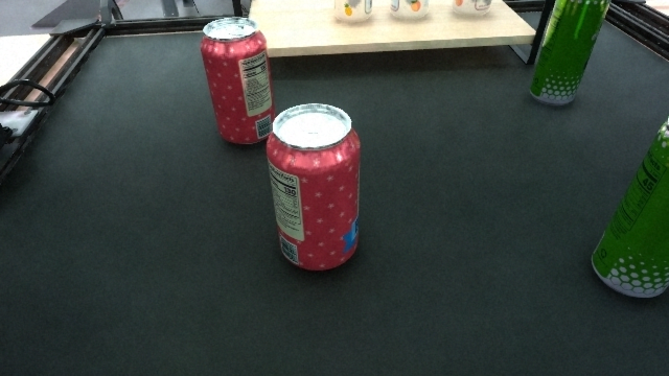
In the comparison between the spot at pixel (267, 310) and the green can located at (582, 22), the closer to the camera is the spot at pixel (267, 310).
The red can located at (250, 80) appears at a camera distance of 44.5 cm.
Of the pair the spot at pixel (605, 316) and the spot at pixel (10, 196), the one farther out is the spot at pixel (10, 196).
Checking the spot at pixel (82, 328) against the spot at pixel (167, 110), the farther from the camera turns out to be the spot at pixel (167, 110).
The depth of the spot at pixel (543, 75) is 53.6 cm.
